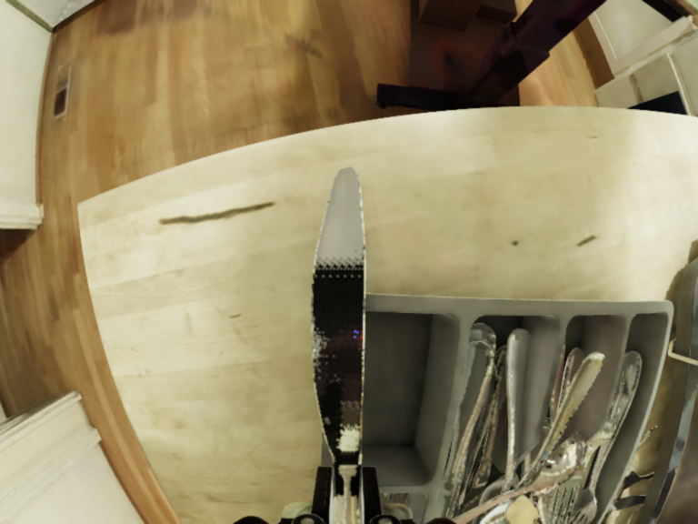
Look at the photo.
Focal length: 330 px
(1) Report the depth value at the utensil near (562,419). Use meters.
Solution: 0.156
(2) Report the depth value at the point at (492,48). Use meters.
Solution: 0.640
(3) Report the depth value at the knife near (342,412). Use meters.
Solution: 0.134
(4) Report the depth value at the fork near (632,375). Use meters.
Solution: 0.186
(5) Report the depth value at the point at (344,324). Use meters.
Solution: 0.133
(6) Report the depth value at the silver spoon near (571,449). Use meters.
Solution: 0.167
